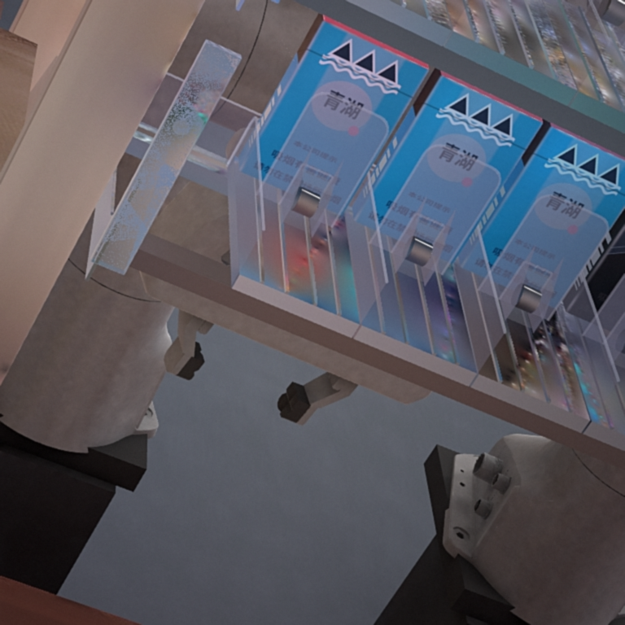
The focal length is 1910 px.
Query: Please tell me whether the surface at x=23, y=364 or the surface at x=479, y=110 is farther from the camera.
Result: the surface at x=23, y=364
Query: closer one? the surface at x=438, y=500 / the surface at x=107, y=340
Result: the surface at x=107, y=340
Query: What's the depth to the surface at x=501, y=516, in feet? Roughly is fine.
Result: 5 feet
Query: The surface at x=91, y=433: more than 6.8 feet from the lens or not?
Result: no
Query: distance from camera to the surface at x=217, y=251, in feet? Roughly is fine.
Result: 3 feet
